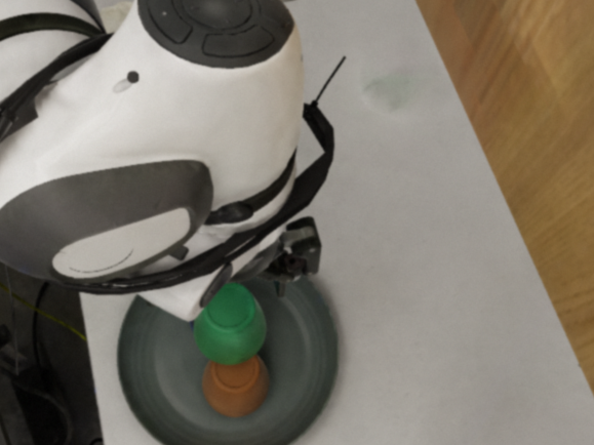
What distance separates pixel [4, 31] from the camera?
31.0cm
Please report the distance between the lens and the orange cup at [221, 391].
67.7cm
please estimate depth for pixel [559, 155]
26.6cm
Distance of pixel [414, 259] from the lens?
84.1cm
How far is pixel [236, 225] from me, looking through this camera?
38.3cm
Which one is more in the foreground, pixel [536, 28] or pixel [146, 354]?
pixel [536, 28]
